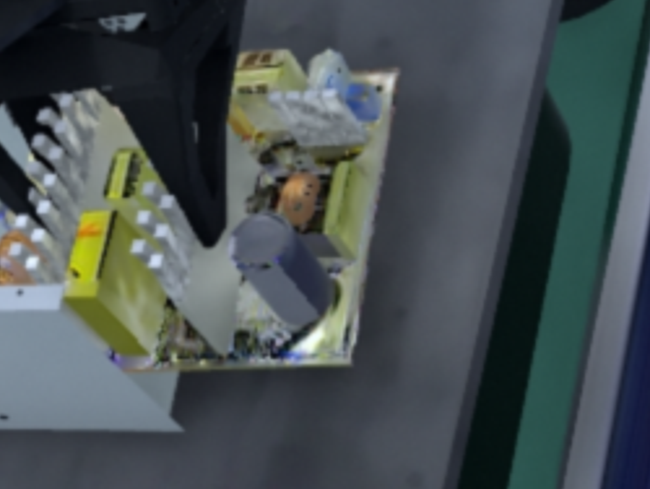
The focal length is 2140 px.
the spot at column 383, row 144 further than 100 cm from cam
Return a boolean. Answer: false
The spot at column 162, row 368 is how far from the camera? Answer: Looks like 69.7 cm.
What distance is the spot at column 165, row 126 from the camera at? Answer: Around 62.9 cm.
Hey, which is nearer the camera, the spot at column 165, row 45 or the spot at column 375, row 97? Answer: Pretty sure it's the spot at column 165, row 45.
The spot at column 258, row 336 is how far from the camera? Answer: It's about 68.9 cm away.
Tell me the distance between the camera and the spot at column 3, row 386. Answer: Around 70.3 cm.
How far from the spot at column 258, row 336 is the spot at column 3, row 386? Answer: Estimated: 8.7 cm.
